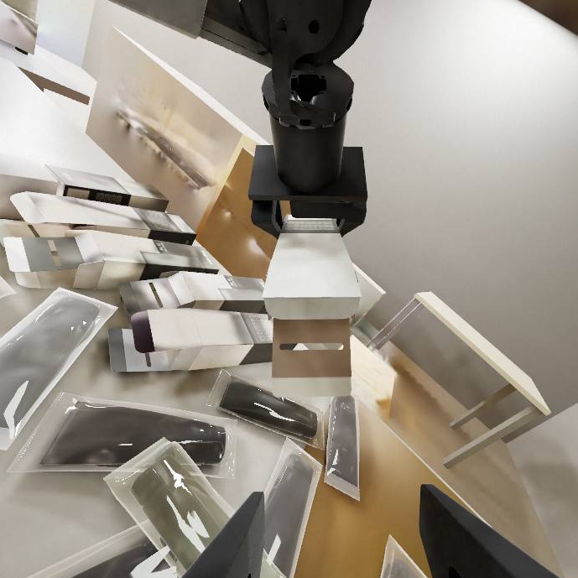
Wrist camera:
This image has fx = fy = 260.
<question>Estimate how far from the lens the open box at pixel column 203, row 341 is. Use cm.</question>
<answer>Its depth is about 32.2 centimeters.</answer>
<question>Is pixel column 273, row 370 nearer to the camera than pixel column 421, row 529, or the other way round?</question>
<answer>Pixel column 421, row 529.</answer>
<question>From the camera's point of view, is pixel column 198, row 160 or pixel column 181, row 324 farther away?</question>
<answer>Pixel column 198, row 160 is the more distant one.</answer>
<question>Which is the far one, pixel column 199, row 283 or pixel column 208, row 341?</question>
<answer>Pixel column 199, row 283 is deeper.</answer>
